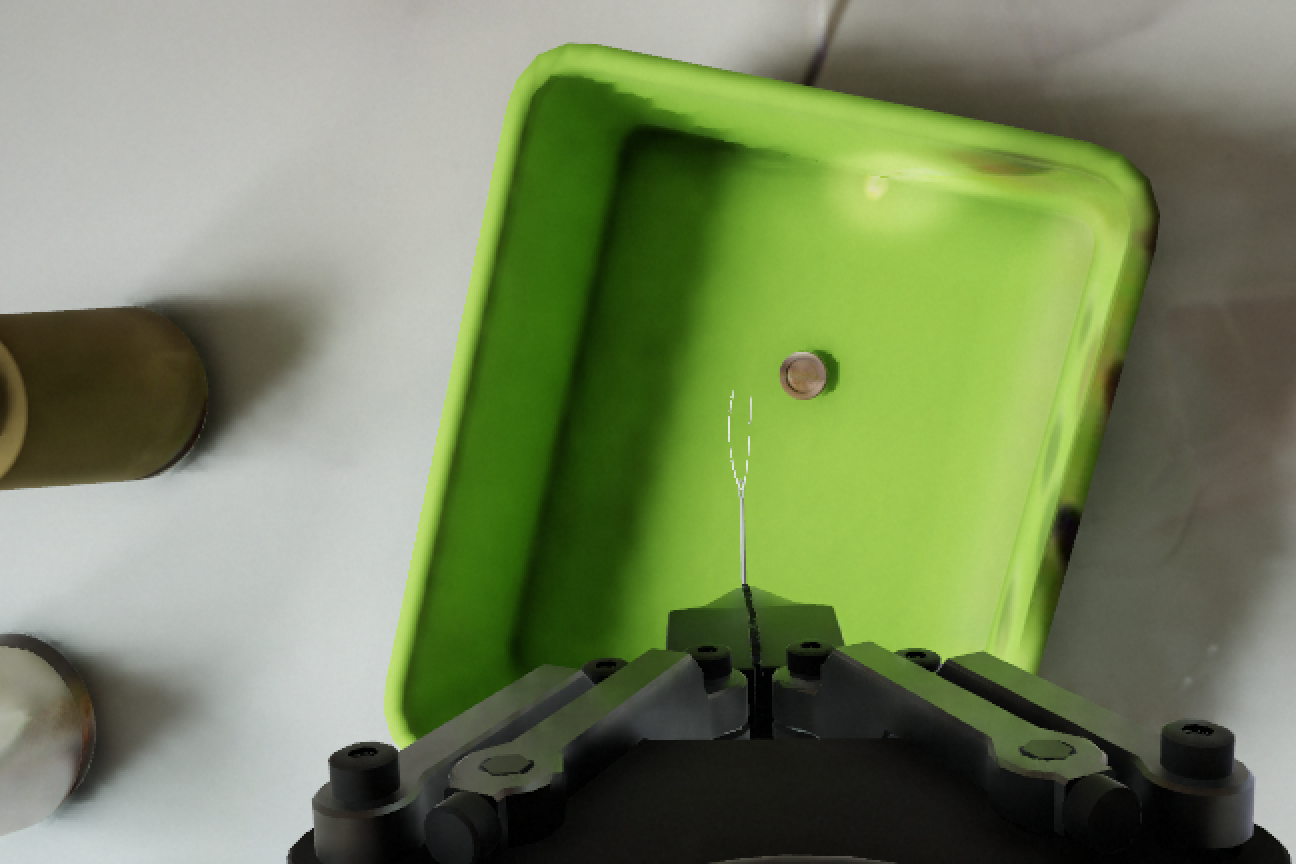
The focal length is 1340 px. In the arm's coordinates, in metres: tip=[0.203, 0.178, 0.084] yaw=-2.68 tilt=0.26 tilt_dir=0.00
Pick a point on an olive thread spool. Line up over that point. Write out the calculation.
Olive thread spool: pixel (111, 419)
Going straight down, the gripper lands at: (803, 543)
Gap right in the picture ≈ -0.153 m
Gap up in the picture ≈ 0.033 m
Picture right, in the arm's axes = (cos(yaw), sin(yaw)) = (cos(-2.68), sin(-2.68)) = (-0.895, -0.445)
Picture up, in the arm's axes = (-sin(yaw), cos(yaw)) = (0.445, -0.895)
Move = gap right * picture right + gap up * picture up = -0.153 * (-0.895, -0.445) + 0.033 * (0.445, -0.895) = (0.152, 0.039) m
Target = tip + move = (0.203, 0.178) + (0.152, 0.039) = (0.355, 0.217) m
Distance to move = sqrt(0.152^2 + 0.039^2) = 0.157 m
Lined up before the move (within 0.02 m)? 0.157 >= 0.02, so no
